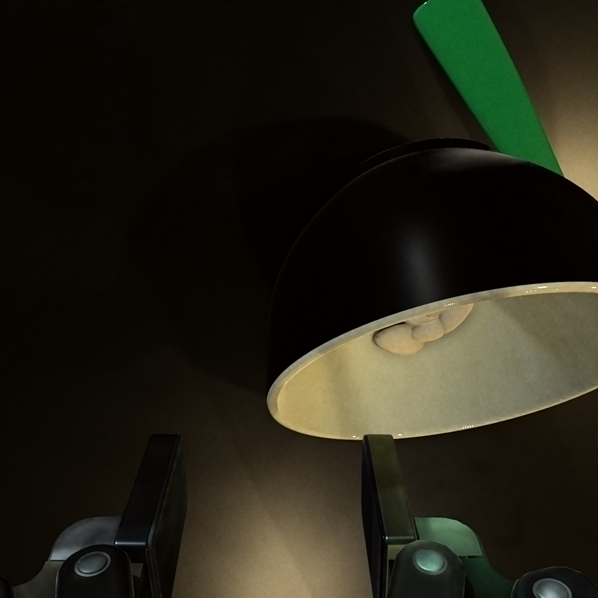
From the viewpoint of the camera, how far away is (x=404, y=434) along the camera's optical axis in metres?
0.243

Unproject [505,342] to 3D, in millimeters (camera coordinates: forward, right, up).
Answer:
(242, 71, -15)

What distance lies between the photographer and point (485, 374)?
9.64 inches

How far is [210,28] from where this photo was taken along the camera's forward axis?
0.227 m

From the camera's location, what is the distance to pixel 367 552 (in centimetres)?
15.1

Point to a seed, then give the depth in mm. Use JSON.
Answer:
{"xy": [393, 341], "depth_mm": 245}

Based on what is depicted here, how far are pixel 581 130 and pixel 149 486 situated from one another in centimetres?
19.5

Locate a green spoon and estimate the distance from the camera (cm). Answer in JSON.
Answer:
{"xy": [463, 29], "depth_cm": 23.0}

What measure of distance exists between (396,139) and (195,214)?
7.4 cm

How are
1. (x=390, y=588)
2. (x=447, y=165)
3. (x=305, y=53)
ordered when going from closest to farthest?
(x=390, y=588), (x=447, y=165), (x=305, y=53)

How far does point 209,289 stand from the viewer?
24.8 cm

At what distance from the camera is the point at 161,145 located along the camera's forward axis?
0.234 m

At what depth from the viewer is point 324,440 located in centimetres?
26.7

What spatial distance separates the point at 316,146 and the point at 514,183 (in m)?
0.090

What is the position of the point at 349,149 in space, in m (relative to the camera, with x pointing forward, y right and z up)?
(0.241, 0.017, 0.052)

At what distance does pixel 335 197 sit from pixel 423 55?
77 mm

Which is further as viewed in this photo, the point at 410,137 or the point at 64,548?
the point at 410,137

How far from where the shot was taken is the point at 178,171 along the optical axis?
237 mm

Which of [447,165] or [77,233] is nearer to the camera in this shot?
[447,165]
